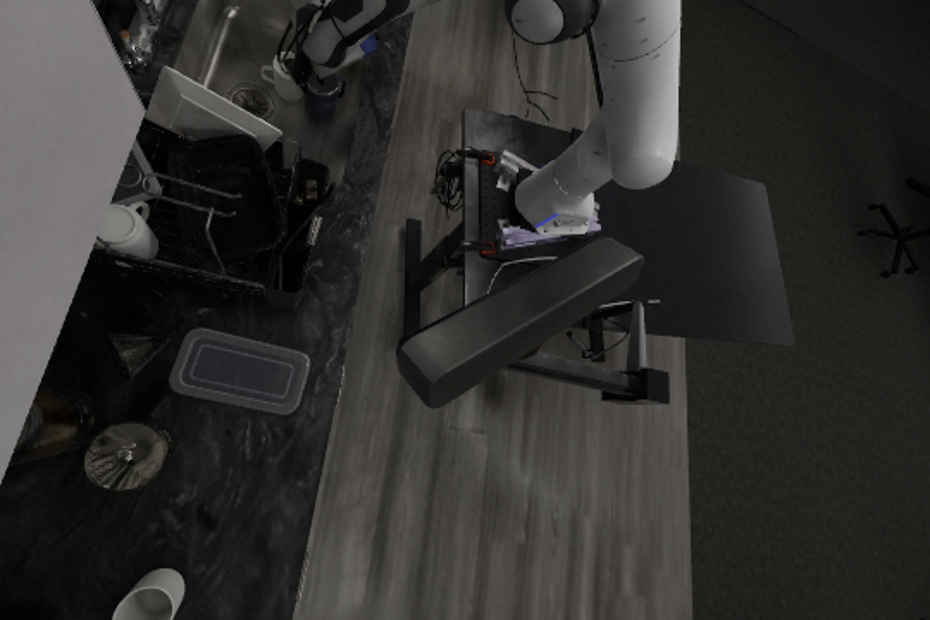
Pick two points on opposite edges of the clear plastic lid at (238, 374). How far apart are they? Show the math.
Physical size: about 12.5 cm
Edge pixels: (232, 404), (247, 339)
Size in pixels = sqrt((247 - 232)^2 + (404 - 339)^2) = 67 px
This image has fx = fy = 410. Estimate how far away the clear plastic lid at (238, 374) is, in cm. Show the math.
Depth = focal length * physical size / size in pixels = 410 * 12.5 / 67 = 76.5 cm
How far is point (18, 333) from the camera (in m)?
0.29
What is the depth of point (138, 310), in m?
0.75
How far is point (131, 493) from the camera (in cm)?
69.5
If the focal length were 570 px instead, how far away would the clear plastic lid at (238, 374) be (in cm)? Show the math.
Depth = focal length * physical size / size in pixels = 570 * 12.5 / 67 = 106.3 cm
